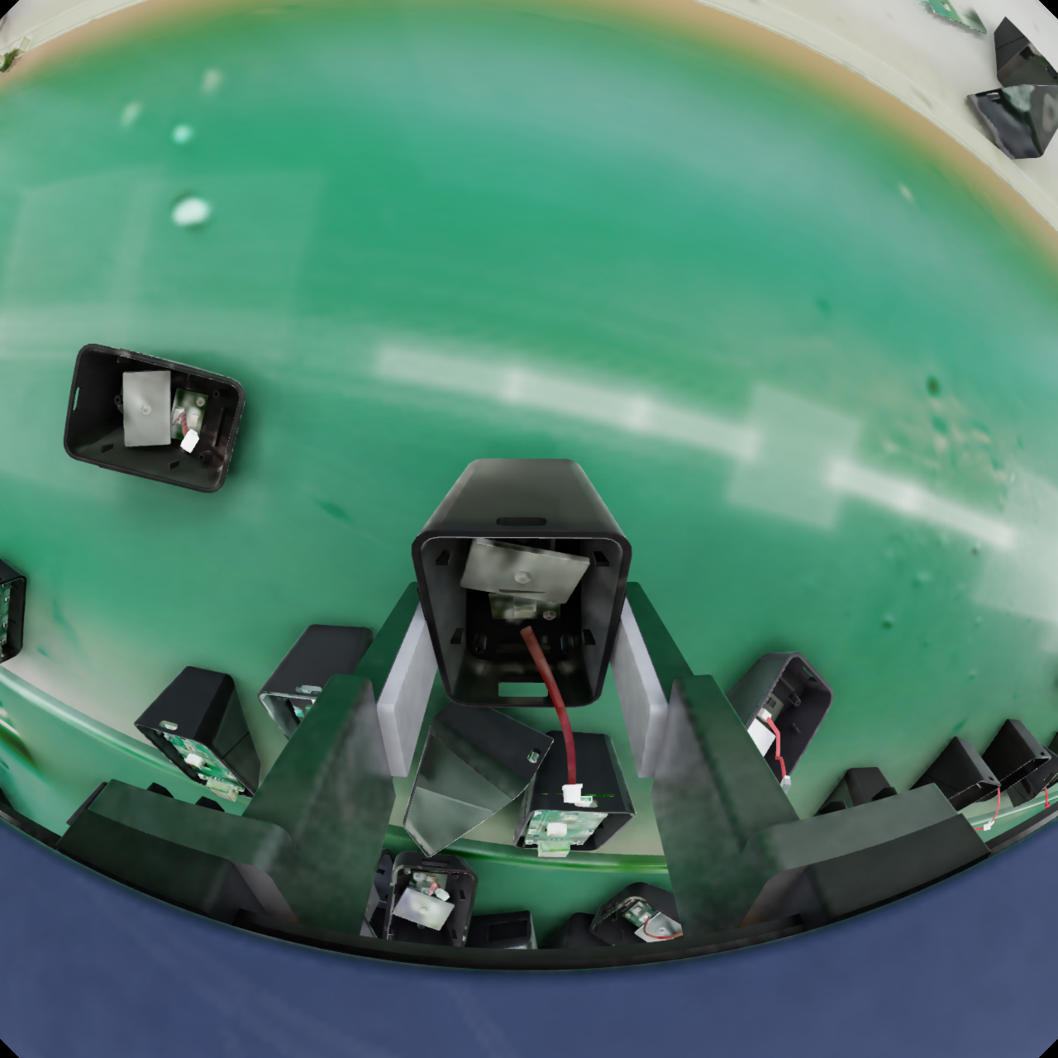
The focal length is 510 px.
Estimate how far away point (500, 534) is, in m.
0.089
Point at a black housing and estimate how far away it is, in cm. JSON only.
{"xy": [535, 536], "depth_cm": 8.9}
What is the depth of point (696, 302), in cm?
15.4
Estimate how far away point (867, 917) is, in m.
0.027
